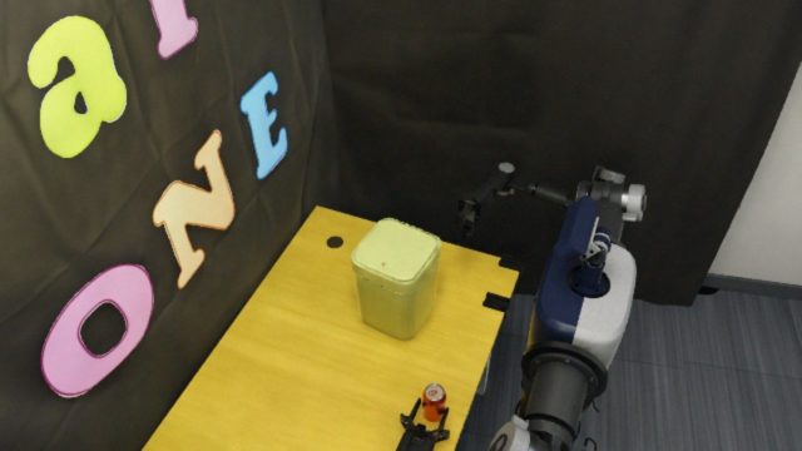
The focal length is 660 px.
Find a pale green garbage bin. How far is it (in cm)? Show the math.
Location: (399, 297)
Endpoints: (386, 334), (400, 221)
Span in the image = √((400 - 386)² + (334 - 221)²) = 114 px
True span ≈ 35.3 cm
Distance = focal length · true span / span in the image = 660 · 35.3 / 114 = 204.4 cm
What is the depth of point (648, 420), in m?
2.651
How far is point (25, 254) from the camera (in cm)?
119.9
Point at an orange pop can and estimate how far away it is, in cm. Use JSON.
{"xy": [432, 393], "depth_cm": 177.6}
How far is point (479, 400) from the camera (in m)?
2.721
